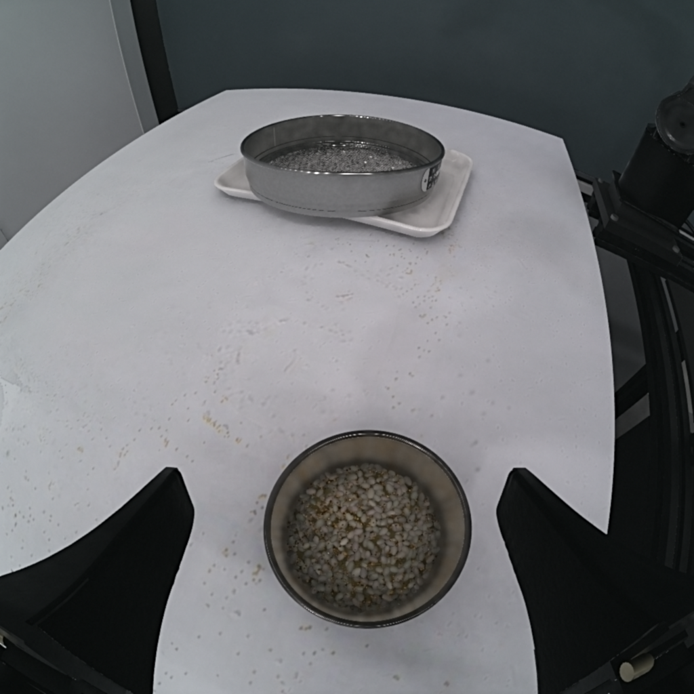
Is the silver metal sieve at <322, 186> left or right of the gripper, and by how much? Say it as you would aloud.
Nineteen millimetres left.
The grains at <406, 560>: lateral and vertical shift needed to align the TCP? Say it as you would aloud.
Twenty-six millimetres right and fifty-three millimetres down.
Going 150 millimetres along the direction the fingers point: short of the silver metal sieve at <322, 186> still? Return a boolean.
True
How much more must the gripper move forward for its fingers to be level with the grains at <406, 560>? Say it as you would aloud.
Twelve millimetres.
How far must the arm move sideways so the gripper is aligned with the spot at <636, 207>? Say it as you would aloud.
Three hundred twenty-nine millimetres right.
